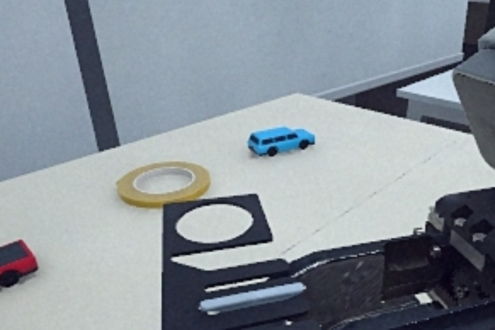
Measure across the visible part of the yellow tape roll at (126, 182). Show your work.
True size ≈ 11.5 cm
Opposite edges: (119, 194), (208, 173)
Size in pixels = sqrt((208 - 119)^2 + (194 - 173)^2) = 91 px
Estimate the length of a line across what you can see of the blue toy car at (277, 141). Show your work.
True size ≈ 10.5 cm
Opposite edges: (248, 147), (312, 134)
Size in pixels = sqrt((312 - 248)^2 + (147 - 134)^2) = 65 px
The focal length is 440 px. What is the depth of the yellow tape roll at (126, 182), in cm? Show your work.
Distance from the camera = focal length * true size / size in pixels = 440 * 11.5 / 91 = 55.6 cm
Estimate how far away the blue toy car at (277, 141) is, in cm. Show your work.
Distance from the camera = focal length * true size / size in pixels = 440 * 10.5 / 65 = 71.1 cm
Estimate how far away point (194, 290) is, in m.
0.14
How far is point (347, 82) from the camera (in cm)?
135.3
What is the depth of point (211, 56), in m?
0.97
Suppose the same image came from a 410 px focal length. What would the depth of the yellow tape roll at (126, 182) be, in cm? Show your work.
Distance from the camera = focal length * true size / size in pixels = 410 * 11.5 / 91 = 51.8 cm
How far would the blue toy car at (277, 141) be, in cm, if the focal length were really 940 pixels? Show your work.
Distance from the camera = focal length * true size / size in pixels = 940 * 10.5 / 65 = 151.8 cm
